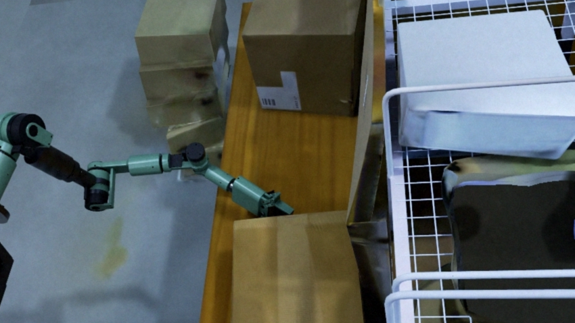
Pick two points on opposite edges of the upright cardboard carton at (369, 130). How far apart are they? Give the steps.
Actual span ≈ 45.4 cm
Opposite edges: (361, 222), (381, 6)
Span in pixels = √((381 - 361)² + (222 - 6)²) = 217 px
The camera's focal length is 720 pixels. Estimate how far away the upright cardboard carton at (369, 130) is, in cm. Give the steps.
Distance from the camera = focal length · actual span / span in pixels = 720 · 45.4 / 217 = 150.6 cm
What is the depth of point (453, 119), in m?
1.292
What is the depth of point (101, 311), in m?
3.040
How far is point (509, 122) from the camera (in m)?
1.266
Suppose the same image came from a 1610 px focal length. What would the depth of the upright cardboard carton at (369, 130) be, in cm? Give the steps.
Distance from the camera = focal length · actual span / span in pixels = 1610 · 45.4 / 217 = 336.8 cm
